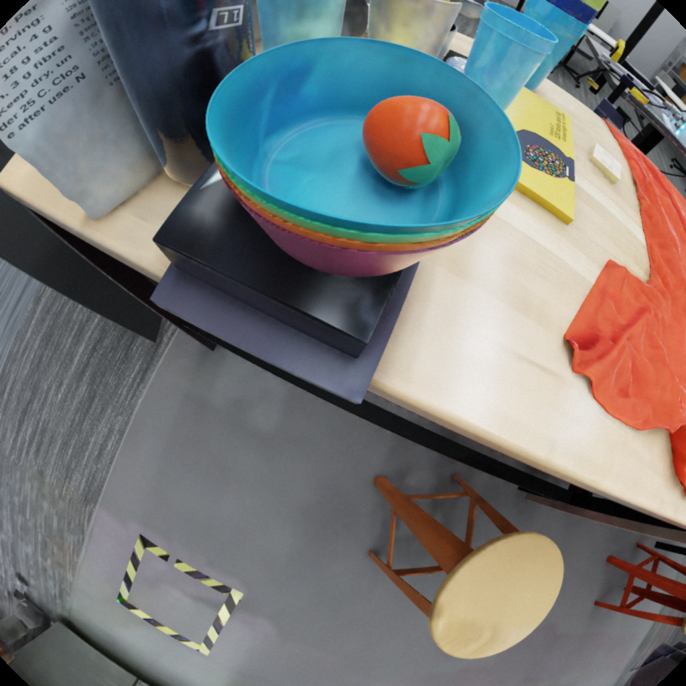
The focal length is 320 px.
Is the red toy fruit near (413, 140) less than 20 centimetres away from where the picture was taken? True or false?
true
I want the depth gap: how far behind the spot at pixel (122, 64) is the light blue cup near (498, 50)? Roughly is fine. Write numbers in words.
seven centimetres
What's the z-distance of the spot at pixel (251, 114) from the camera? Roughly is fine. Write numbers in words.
twelve centimetres
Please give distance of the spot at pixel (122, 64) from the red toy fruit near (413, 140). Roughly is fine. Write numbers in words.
seventeen centimetres
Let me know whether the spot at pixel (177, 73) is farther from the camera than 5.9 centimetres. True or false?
true
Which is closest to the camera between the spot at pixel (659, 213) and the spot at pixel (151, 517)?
the spot at pixel (659, 213)
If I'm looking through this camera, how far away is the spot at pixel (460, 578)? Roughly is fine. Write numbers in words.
forty-six centimetres
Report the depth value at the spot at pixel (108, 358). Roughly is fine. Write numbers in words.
one hundred fifteen centimetres
